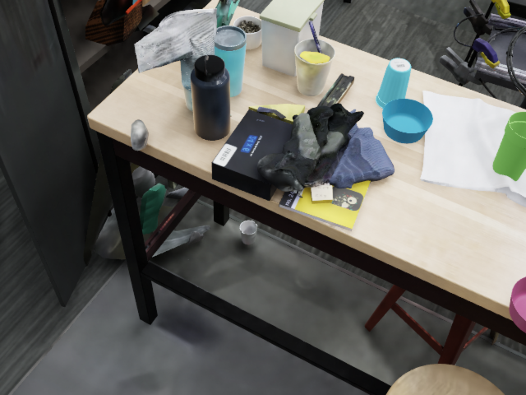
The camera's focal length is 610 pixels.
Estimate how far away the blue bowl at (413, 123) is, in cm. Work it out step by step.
True size ≈ 12.2 cm
Edges: (382, 121), (433, 121)
Size in pixels = 433 − 382 = 51 px
Depth = focal length × true size ÷ size in pixels = 610 × 12.2 ÷ 51 = 145.9 cm
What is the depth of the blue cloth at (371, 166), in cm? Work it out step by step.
True size ≈ 11.7 cm
Edges: (343, 153), (390, 175)
Size in pixels = √((390 − 343)² + (175 − 153)²) = 52 px
Depth = focal length × true size ÷ size in pixels = 610 × 11.7 ÷ 52 = 137.2 cm
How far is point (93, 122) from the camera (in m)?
1.47
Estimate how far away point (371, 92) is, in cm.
157.3
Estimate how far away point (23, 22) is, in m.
1.61
